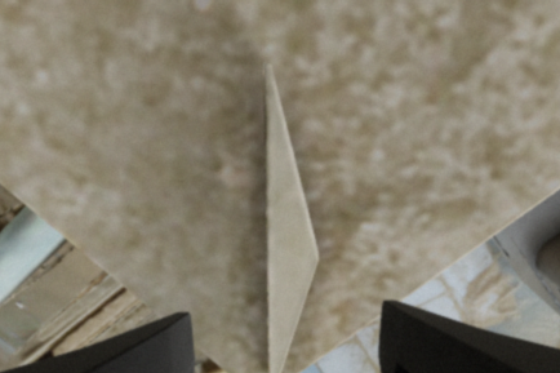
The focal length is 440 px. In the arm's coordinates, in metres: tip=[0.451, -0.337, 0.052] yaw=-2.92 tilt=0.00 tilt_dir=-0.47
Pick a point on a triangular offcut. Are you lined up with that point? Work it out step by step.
Triangular offcut: pixel (297, 241)
Spot straight below the gripper: (287, 278)
Error right in the picture ≈ 0.002 m
Error up in the picture ≈ 0.011 m
Picture right, in the arm's axes = (cos(yaw), sin(yaw)) = (cos(-2.92), sin(-2.92)) = (-0.976, -0.220)
Picture up, in the arm's axes = (-sin(yaw), cos(yaw)) = (0.220, -0.976)
Move = error right × picture right + error up × picture up = 0.002 × (-0.976, -0.220) + 0.011 × (0.220, -0.976) = (0.000, -0.011) m
Goal = tip + move = (0.451, -0.337) + (0.000, -0.011) = (0.451, -0.348) m
Length of the move = √(0.000² + (-0.011)²) = 0.011 m
Lined up (within 0.02 m)? 0.011 < 0.02, so yes
